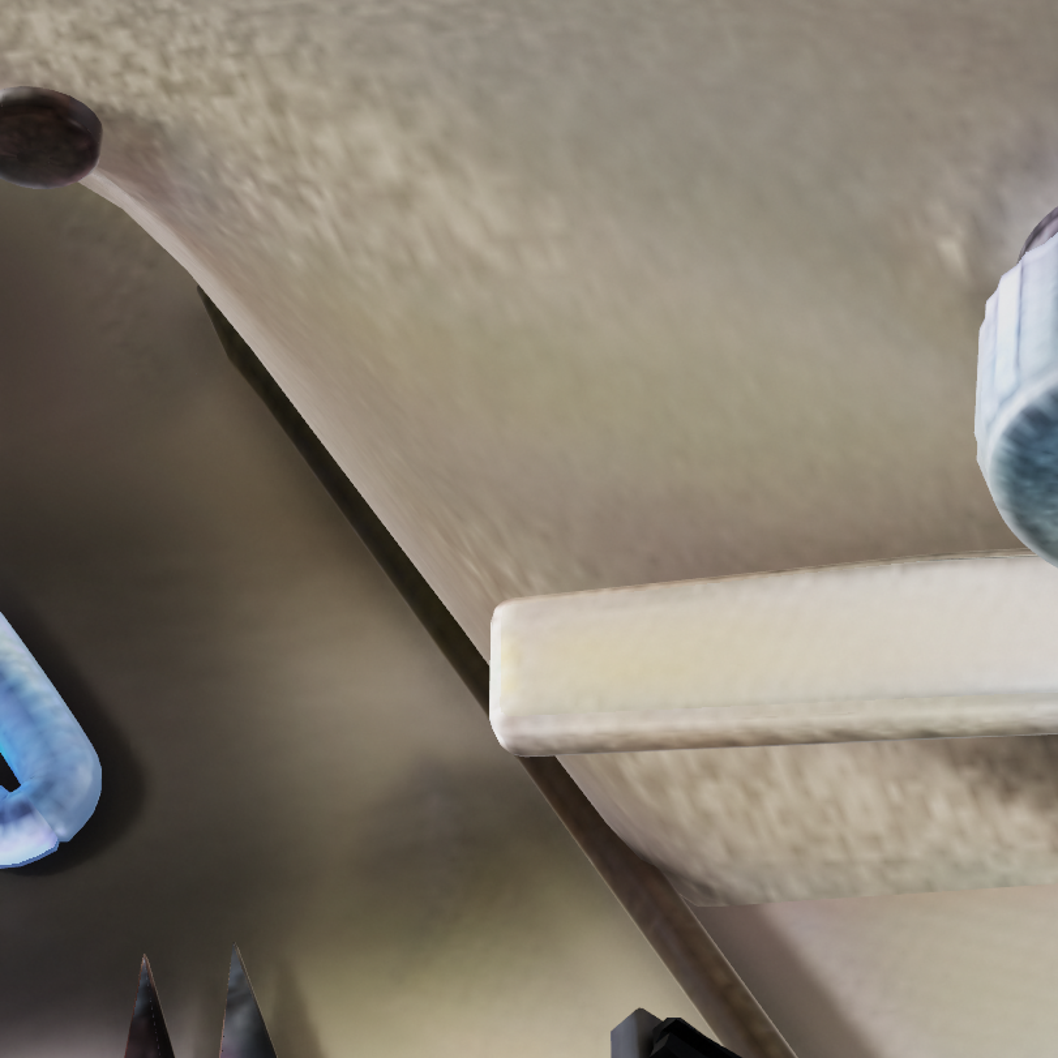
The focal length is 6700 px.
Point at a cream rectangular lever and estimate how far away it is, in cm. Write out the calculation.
Position in the image: (778, 651)
Endpoints: (825, 564), (833, 743)
Span in pixels = √((833 − 825)² + (743 − 564)²) = 179 px
Real span ≈ 1.8 cm
Distance from the camera = focal length × real span / span in pixels = 6700 × 1.8 / 179 = 67.4 cm
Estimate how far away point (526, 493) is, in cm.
66.0
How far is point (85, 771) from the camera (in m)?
0.74
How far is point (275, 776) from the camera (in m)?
0.74
